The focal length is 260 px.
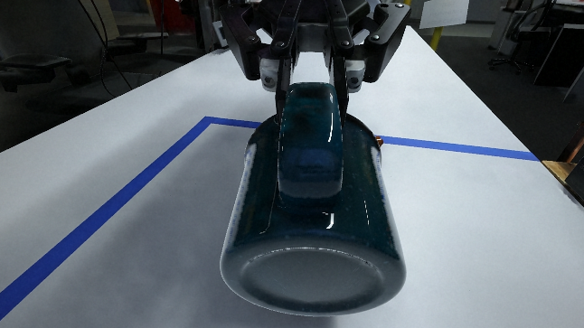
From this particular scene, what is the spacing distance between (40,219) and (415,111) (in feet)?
1.861

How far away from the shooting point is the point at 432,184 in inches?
12.42

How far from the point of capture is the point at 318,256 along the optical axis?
0.118 m

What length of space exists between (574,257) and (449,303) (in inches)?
5.45

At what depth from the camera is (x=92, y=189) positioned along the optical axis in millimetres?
311

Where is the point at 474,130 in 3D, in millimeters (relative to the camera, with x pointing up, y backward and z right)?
(57, -424, 302)

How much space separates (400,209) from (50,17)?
1.649 metres

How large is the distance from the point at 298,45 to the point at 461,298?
23.1 cm

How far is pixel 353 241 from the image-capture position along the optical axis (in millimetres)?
104

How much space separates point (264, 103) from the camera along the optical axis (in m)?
0.519

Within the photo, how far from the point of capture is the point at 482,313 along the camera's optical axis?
198mm

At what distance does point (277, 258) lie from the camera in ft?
0.401

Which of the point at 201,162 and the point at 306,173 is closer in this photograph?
the point at 306,173

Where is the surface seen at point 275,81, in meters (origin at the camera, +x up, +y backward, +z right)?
(0.048, -0.147, -0.010)

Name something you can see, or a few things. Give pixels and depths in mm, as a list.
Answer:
- dark teal mug (278, 252): 118 mm

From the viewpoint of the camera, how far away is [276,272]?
0.432 ft

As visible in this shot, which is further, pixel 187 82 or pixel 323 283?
pixel 187 82
